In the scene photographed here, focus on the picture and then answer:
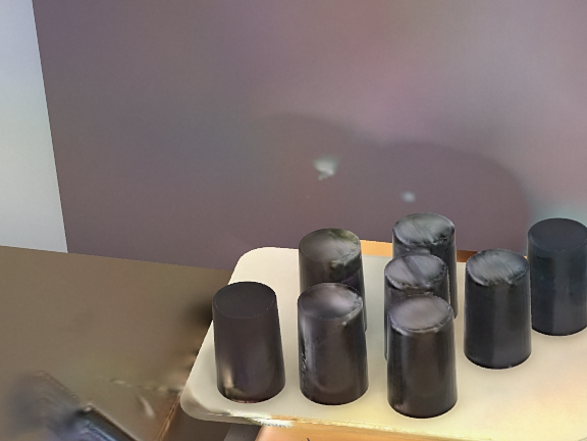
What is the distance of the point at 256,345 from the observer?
6.357 feet

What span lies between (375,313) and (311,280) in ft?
0.369

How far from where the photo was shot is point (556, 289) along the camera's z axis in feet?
6.587

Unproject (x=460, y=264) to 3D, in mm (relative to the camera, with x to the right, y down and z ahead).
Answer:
(181, 48, 2136)

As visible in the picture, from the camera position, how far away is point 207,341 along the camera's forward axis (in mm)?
2045

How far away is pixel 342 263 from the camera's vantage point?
6.549ft

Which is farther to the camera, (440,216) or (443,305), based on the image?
(440,216)

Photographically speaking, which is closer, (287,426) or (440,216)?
(287,426)

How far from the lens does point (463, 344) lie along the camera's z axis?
202.1 centimetres

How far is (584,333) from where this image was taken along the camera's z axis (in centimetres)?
204.2

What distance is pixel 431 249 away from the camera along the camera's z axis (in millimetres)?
2010

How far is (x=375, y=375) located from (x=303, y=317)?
0.125 m

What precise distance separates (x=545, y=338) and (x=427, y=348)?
0.197m

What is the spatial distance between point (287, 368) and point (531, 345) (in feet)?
0.823

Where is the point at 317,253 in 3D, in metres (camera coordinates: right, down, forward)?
(0.025, 0.034, 2.010)

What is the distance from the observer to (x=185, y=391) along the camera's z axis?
77.79 inches
